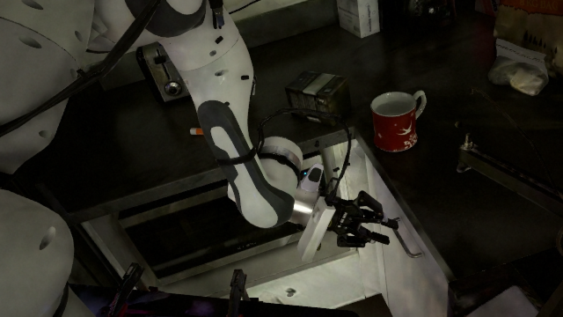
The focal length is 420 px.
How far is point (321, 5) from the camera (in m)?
1.448
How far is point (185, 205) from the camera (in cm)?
118.9
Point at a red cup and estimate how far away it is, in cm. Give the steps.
Location: (393, 121)
Opposite edges: (398, 91), (400, 151)
Apparent size = sqrt((400 - 398)**2 + (151 - 91)**2) = 60 px
Physical size ~ 12.9 cm
Distance = focal length * physical size / apparent size = 420 * 12.9 / 60 = 90.3 cm
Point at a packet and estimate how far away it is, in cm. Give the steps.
Location: (531, 72)
Opposite edges: (495, 60), (548, 78)
Apparent size = sqrt((548 - 495)**2 + (78 - 60)**2) = 56 px
Physical size ~ 13.3 cm
Distance = focal length * physical size / apparent size = 420 * 13.3 / 56 = 99.8 cm
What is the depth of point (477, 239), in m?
0.679
